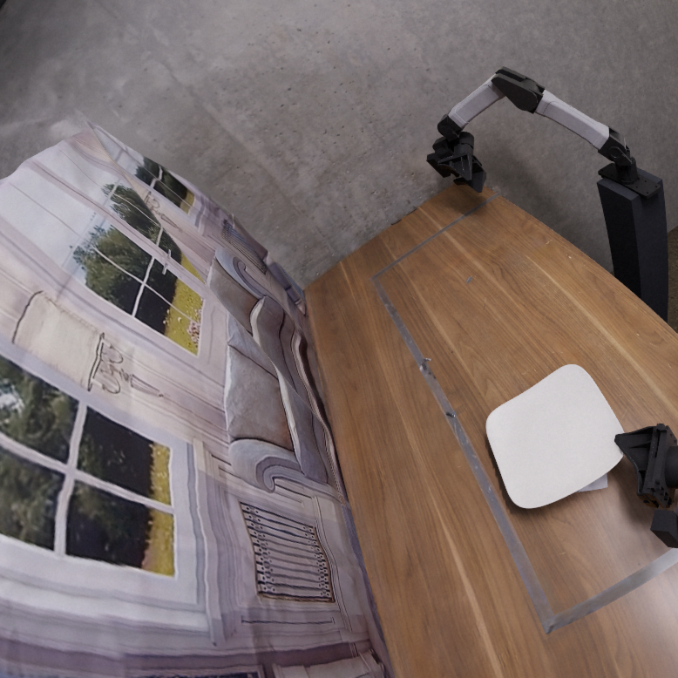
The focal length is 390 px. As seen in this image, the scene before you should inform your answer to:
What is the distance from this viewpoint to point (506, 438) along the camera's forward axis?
2.005ft

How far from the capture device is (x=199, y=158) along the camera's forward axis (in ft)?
3.619

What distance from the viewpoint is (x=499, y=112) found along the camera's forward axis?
1141 mm

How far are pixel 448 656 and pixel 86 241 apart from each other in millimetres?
854

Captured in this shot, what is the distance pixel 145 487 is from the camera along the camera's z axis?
37.0cm

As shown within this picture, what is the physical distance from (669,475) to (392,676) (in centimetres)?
53.8

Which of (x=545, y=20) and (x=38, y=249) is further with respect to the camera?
(x=545, y=20)

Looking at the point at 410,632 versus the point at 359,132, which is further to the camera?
the point at 359,132

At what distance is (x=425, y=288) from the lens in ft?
3.393

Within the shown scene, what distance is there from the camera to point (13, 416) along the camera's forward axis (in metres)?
0.270

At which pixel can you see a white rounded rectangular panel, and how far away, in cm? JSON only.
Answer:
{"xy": [538, 452], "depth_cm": 56.0}

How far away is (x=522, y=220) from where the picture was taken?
968mm

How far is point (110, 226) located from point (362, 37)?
3.048 ft

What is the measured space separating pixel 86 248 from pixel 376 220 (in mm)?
1027

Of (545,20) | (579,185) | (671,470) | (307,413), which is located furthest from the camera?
(579,185)

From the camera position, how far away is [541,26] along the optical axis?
934 millimetres

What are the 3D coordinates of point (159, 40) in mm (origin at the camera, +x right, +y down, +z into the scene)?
(-527, -889, 842)

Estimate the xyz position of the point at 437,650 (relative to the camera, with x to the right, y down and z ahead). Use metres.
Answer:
(0.155, 0.495, 0.473)
